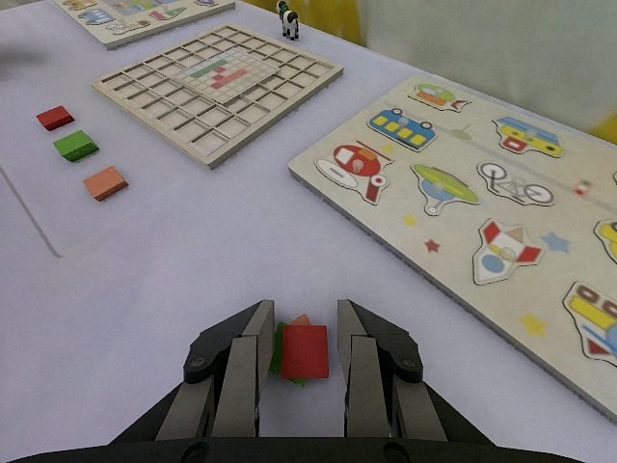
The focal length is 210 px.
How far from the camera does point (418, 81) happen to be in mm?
247

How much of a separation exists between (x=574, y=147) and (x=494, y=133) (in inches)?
2.73

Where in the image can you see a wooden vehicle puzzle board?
(505, 304)

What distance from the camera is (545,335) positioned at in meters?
0.12

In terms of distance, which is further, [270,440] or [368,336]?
[368,336]

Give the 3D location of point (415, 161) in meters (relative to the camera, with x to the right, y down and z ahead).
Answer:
(0.096, -0.062, 0.187)

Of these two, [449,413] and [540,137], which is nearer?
[449,413]

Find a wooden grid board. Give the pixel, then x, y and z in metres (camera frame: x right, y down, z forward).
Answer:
(172, 108), at (-0.146, -0.132, 0.224)

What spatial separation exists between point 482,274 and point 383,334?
0.10 metres

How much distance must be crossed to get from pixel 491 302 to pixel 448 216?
0.207 ft

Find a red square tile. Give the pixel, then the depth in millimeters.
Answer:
[309, 353], 116 millimeters

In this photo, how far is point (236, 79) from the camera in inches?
9.70

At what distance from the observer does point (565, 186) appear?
0.567 ft

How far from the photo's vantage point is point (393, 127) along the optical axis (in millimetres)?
207

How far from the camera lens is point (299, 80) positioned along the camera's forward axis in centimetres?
25.4

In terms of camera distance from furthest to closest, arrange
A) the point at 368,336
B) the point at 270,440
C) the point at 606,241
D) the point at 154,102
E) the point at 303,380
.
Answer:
1. the point at 154,102
2. the point at 606,241
3. the point at 303,380
4. the point at 368,336
5. the point at 270,440

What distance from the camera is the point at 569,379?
112 millimetres

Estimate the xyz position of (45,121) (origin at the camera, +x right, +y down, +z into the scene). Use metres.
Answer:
(-0.273, -0.115, 0.217)

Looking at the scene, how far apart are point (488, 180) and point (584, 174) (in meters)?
0.09

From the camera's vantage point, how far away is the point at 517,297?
0.13 m
